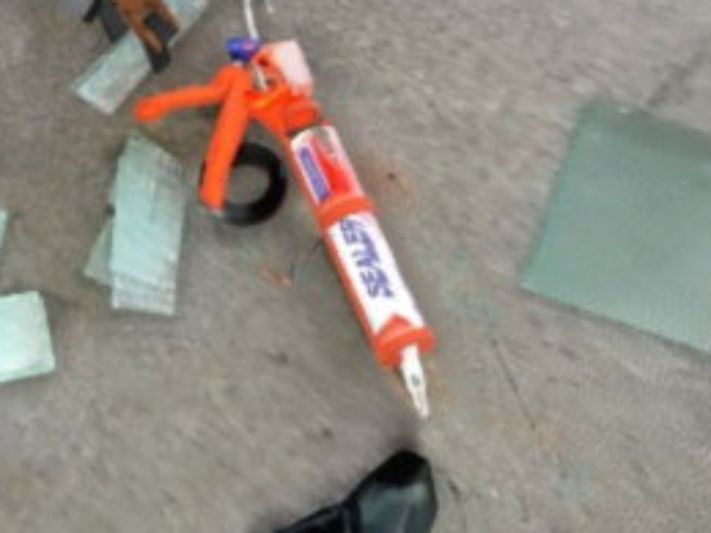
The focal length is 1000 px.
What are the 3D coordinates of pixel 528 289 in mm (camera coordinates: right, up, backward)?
(159, -21, -915)

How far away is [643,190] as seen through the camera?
0.948 meters

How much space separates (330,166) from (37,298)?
0.938 ft

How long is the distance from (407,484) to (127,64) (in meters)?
0.492

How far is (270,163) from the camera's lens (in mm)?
947

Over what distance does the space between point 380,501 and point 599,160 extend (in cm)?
38.7

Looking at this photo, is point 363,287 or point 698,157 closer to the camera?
point 363,287

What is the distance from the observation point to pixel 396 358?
88.5 centimetres

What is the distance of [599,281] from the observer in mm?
917

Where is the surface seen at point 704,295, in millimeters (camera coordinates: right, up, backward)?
(321, -26, -910)

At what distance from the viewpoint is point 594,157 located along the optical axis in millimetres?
962

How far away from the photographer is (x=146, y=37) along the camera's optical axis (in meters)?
0.922

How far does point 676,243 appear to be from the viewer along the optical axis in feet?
3.047

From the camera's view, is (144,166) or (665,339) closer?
(665,339)

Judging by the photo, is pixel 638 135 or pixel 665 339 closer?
pixel 665 339

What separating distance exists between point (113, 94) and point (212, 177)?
14.9 centimetres

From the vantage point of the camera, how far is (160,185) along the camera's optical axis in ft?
3.104

